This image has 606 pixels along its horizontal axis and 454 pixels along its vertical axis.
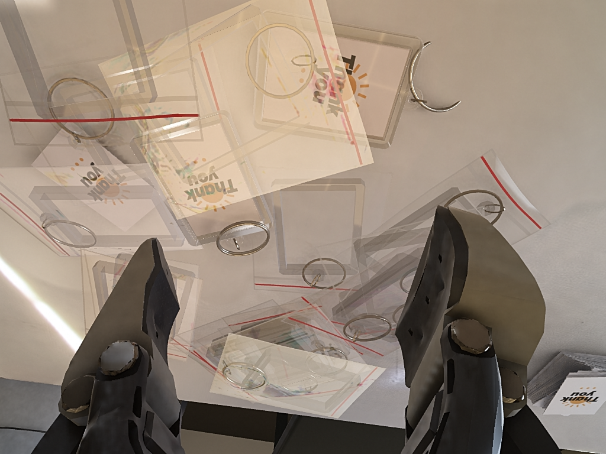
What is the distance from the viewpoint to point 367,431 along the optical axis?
686mm

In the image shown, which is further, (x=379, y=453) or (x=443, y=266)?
(x=379, y=453)

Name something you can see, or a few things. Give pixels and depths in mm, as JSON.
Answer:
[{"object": "translucent rectangular packet", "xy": [298, 376], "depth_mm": 212}, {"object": "keychain", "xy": [369, 36], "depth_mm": 135}]

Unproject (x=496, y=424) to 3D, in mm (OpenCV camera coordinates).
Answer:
(33, 33, 62)

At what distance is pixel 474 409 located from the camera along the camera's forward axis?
0.205 feet

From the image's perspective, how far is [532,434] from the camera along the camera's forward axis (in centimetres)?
7.8

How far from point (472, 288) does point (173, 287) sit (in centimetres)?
9.0

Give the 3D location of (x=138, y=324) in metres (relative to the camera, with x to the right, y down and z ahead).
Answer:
(-0.041, 0.024, 0.092)

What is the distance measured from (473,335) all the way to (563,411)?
0.278m

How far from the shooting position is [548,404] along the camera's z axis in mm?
271

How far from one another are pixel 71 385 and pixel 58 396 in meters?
0.395

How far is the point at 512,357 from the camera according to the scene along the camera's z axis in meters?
0.083

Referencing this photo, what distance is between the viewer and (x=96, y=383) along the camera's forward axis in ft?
0.240

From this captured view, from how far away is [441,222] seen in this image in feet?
0.299

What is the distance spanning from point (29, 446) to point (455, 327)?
451 millimetres

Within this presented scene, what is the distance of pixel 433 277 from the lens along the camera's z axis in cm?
10.2

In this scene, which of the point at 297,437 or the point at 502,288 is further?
the point at 297,437

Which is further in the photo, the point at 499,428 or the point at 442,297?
the point at 442,297
